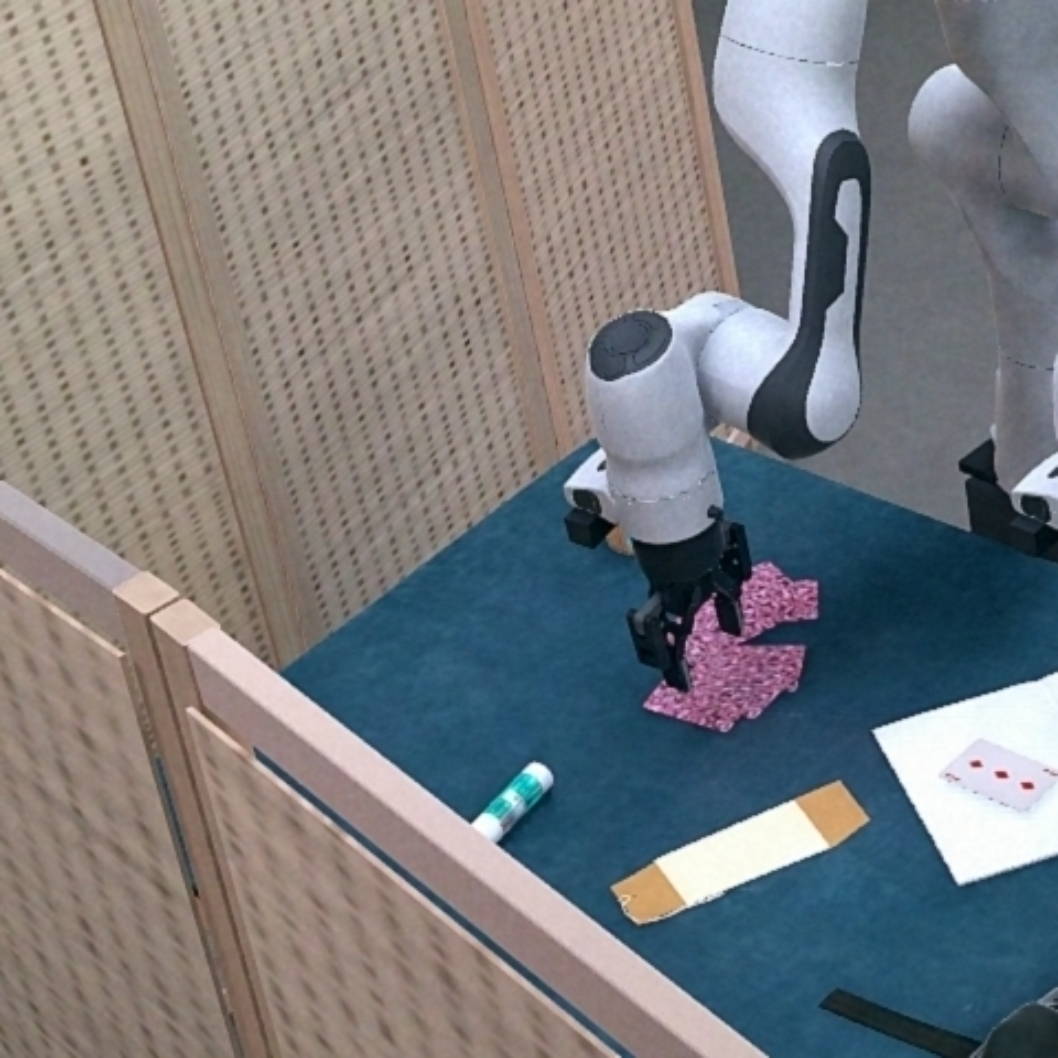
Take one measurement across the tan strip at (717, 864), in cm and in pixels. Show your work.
Physical size ≈ 21.3 cm
Opposite edges: (621, 906), (857, 804)
Size in pixels = √((857 - 621)² + (906 - 804)²) = 257 px
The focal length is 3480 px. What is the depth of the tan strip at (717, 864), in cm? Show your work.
Depth = focal length · physical size / size in pixels = 3480 · 21.3 / 257 = 288.4 cm
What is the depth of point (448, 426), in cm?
390.2
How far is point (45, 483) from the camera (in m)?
3.391
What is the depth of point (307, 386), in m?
3.661
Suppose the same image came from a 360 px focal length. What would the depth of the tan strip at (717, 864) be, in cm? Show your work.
Depth = focal length · physical size / size in pixels = 360 · 21.3 / 257 = 29.8 cm
